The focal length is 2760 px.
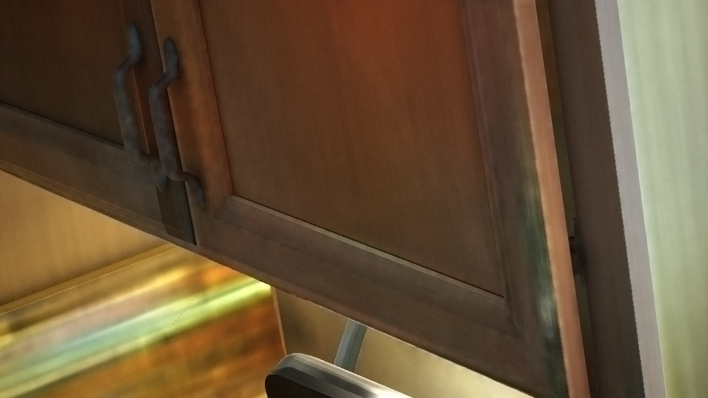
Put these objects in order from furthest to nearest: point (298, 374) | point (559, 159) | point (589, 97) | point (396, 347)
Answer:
point (396, 347)
point (298, 374)
point (559, 159)
point (589, 97)

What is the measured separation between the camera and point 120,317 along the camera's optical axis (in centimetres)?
248.3

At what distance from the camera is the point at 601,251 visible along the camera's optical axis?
5.320ft

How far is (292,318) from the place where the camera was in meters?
2.601

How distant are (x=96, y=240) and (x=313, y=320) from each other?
224 mm

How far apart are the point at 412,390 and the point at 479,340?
75.5 cm

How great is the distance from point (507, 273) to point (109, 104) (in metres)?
0.488

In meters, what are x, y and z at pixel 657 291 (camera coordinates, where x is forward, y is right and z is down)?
(1.625, 0.178, 0.055)

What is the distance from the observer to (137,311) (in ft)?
8.177

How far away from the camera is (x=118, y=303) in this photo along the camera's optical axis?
2.480 m

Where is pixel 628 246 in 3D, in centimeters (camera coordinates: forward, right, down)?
(160.1, 15.9, 2.7)

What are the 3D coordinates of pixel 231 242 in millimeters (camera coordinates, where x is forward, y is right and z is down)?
(1937, -86, 30)

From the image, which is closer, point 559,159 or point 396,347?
point 559,159

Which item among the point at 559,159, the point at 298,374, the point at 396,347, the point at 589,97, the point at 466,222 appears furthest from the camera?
the point at 396,347

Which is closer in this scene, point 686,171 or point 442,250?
point 686,171

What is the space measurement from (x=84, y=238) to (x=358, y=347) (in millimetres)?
276

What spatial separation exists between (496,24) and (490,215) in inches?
5.56

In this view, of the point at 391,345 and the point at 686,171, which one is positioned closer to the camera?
the point at 686,171

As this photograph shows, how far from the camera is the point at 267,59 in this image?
5.999 feet

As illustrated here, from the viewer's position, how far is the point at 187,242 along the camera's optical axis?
78.80 inches

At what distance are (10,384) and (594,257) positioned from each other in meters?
0.925

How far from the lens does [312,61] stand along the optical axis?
1.782 meters

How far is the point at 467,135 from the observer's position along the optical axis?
1.659 m
